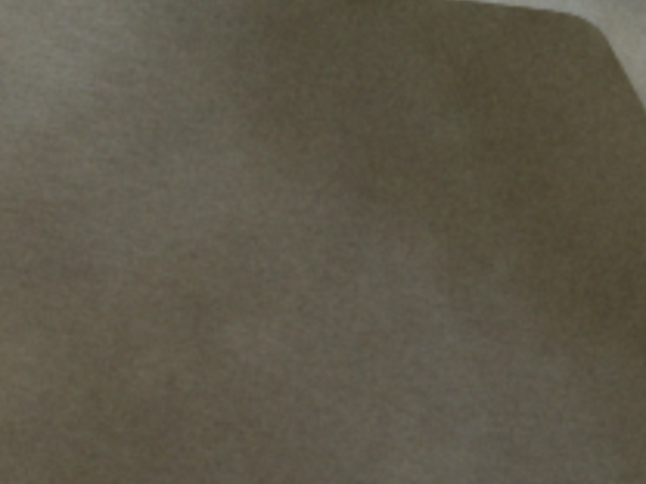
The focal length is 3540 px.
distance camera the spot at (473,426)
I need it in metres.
around 0.273 m
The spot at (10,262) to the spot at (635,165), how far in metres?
around 0.061 m
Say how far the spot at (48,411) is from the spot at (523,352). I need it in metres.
around 0.041 m
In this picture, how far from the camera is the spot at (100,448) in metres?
around 0.262 m
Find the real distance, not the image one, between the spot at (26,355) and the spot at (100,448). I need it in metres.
around 0.012 m
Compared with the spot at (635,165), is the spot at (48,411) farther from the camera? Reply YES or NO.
NO
